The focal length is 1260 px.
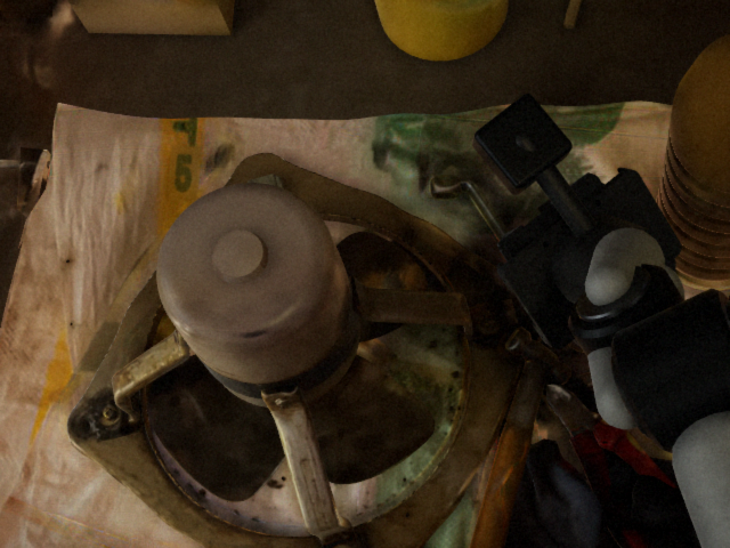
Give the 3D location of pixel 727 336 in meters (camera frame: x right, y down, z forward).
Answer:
(0.163, 0.028, 0.566)

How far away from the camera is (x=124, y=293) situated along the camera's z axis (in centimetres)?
95.1

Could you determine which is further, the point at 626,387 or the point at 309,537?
the point at 309,537

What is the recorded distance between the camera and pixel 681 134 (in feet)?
2.379

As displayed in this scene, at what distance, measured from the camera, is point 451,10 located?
1.230 meters

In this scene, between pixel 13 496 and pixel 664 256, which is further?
pixel 13 496

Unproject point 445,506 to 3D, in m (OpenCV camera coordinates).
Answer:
(0.055, 0.159, 0.858)

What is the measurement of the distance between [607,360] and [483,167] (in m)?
0.347

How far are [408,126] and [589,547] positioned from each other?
346 millimetres

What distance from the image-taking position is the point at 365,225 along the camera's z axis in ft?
3.071

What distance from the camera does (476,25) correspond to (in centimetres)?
127.5

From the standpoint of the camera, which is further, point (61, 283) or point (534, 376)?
point (61, 283)

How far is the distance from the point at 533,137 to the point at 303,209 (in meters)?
0.136

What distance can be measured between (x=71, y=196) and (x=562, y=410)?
1.344 feet

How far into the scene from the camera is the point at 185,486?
0.894 meters

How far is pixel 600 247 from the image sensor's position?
0.681 m

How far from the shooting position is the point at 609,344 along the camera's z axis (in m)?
0.632
